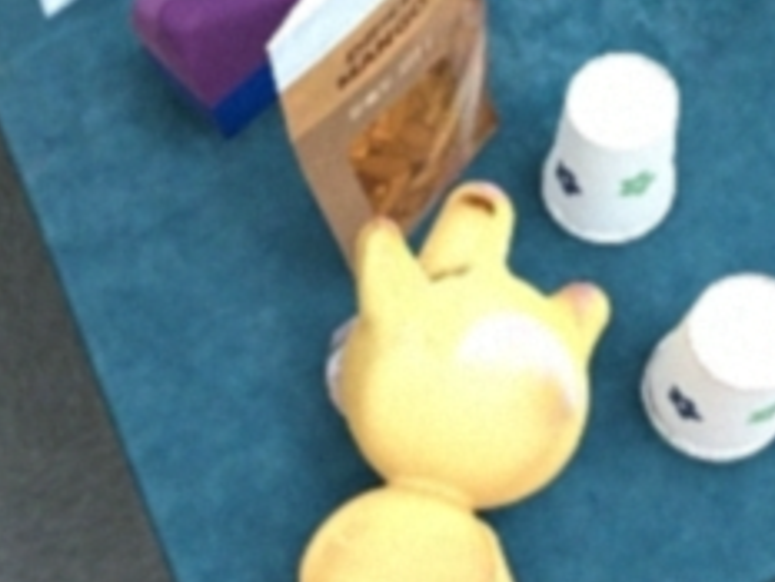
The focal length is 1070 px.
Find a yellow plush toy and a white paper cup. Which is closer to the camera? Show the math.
Yellow plush toy: pixel (470, 347), depth: about 47.2 cm
White paper cup: pixel (626, 138), depth: about 53.0 cm
Compare the depths: 47.2 < 53.0
Answer: yellow plush toy
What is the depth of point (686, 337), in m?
0.49
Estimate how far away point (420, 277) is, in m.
0.49
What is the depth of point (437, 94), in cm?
53.4
